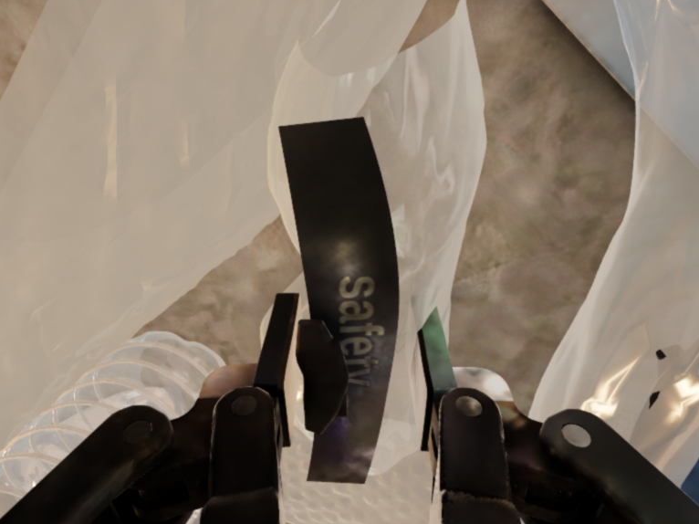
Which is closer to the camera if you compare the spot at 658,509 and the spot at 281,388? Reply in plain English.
Looks like the spot at 658,509.
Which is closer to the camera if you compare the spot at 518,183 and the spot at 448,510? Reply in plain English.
Looks like the spot at 448,510.
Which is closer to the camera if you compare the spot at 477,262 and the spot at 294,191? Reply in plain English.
Looks like the spot at 294,191.
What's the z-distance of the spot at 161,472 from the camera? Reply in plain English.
That's 8.7 centimetres.
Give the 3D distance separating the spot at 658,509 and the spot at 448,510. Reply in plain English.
roughly 3.5 centimetres
